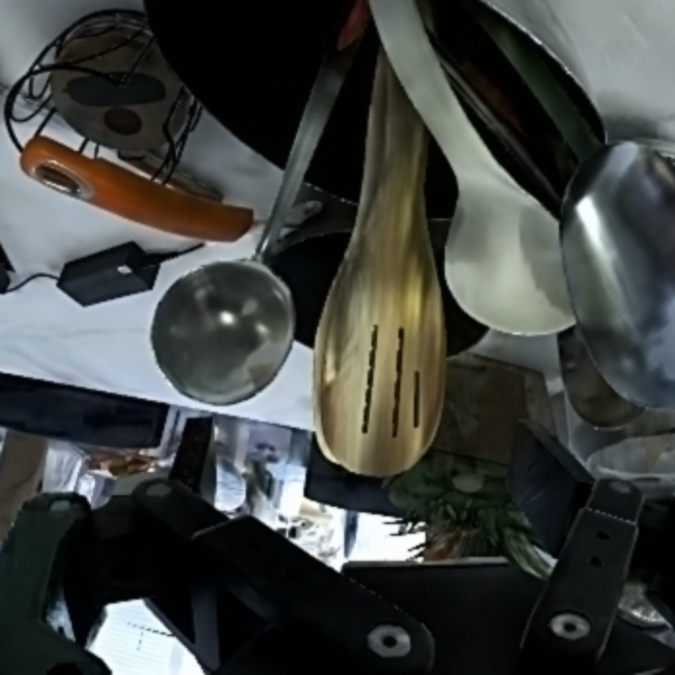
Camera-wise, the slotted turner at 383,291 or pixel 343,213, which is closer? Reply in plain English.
Between the slotted turner at 383,291 and pixel 343,213, the one closer to the camera is the slotted turner at 383,291.
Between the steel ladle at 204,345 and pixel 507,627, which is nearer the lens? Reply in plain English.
From the camera's viewpoint, the closer of pixel 507,627 and the steel ladle at 204,345 is pixel 507,627.
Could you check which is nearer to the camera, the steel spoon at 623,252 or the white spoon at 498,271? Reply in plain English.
Comparing the steel spoon at 623,252 and the white spoon at 498,271, the smaller distance from the camera belongs to the steel spoon.
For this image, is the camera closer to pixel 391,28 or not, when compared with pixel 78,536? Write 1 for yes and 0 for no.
0
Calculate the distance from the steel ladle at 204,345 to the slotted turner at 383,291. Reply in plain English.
A straight line from the steel ladle at 204,345 to the slotted turner at 383,291 would be 9.7 centimetres long.
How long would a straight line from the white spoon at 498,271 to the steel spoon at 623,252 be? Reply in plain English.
The white spoon at 498,271 and the steel spoon at 623,252 sit about 8.8 centimetres from each other.
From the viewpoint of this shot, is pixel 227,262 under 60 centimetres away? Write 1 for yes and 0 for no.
1
